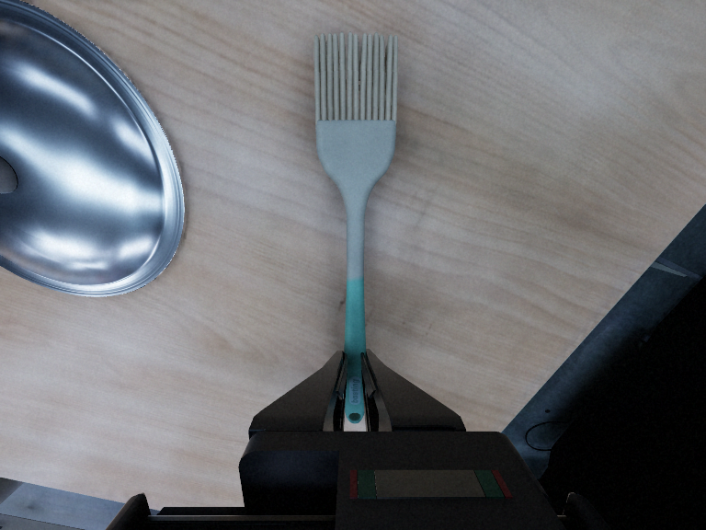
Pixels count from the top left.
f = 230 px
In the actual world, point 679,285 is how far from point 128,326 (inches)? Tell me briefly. Taking depth into account, point 679,285 and point 128,326 are 57.4 in apart.
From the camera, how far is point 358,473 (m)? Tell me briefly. The distance between the lens and point 358,473 is 0.051 m.
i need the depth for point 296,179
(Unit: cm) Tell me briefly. From where the picture was taken, point 296,179 is about 12.6 cm away.
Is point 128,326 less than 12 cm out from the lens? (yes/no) No.
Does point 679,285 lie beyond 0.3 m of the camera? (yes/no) Yes.
